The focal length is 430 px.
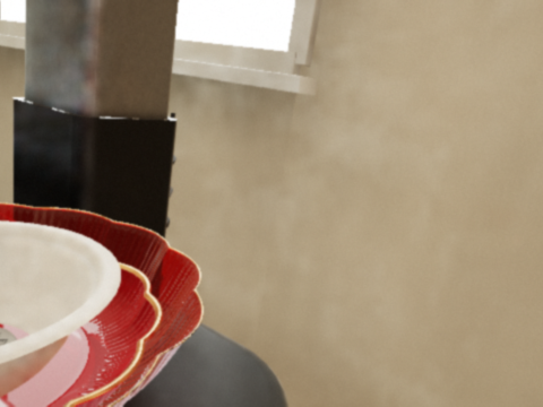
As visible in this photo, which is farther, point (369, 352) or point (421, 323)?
point (369, 352)

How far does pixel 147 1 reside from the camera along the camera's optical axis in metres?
0.47

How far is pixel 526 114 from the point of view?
2.560 feet

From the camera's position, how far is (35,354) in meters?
0.16

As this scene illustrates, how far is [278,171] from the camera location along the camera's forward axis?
1052 millimetres

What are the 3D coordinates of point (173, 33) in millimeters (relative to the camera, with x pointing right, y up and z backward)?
(-115, 201, -508)

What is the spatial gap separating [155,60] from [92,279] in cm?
35.9

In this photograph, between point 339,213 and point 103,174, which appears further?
point 339,213

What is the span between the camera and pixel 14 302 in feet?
0.74

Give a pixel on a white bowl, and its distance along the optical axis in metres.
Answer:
[8, 286], 0.227 metres

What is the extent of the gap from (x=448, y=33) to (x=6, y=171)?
160.9cm

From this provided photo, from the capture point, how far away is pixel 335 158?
974mm

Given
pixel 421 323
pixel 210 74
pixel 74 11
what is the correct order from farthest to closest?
pixel 210 74, pixel 421 323, pixel 74 11

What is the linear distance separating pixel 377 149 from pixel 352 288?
12.77 inches

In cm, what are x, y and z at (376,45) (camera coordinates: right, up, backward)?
(21.6, 32.6, -89.3)

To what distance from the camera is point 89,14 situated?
1.378 ft

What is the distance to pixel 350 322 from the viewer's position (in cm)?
101.7

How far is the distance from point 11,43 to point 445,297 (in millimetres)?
1461
